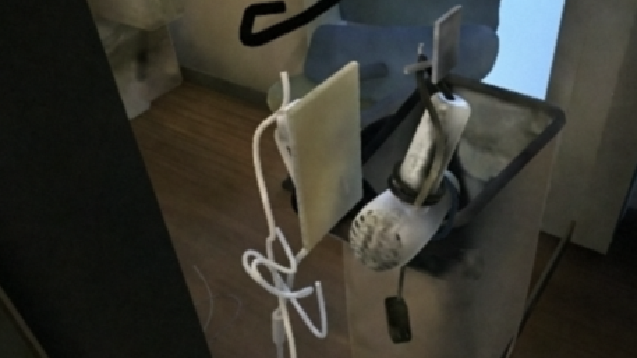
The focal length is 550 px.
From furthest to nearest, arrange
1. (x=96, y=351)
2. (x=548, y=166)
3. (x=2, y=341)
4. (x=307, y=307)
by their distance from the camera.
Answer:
(x=307, y=307)
(x=548, y=166)
(x=96, y=351)
(x=2, y=341)

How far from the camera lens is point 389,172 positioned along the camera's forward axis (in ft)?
3.784

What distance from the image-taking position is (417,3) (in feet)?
5.293

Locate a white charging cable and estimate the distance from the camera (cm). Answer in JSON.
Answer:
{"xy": [272, 229], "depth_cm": 40.5}

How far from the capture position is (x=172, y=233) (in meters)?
1.839

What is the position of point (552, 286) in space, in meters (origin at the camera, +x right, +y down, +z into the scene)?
(0.655, 0.300, 1.537)

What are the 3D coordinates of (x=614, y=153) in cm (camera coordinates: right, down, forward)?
(76.9, -6.5, 142.8)

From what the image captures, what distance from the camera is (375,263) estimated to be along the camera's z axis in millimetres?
547

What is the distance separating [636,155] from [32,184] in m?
1.508

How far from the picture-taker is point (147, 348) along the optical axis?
266mm

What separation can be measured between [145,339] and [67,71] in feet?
0.447

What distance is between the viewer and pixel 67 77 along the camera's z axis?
0.616ft

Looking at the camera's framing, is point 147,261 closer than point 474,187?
Yes

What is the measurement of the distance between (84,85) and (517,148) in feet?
3.569

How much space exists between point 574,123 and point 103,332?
1448 mm

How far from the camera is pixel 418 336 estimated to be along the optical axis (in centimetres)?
110.6

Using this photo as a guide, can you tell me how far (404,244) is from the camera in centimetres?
53.8

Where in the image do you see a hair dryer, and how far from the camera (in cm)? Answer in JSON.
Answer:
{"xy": [430, 153], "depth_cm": 52.6}

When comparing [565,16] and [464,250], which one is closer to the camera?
[464,250]
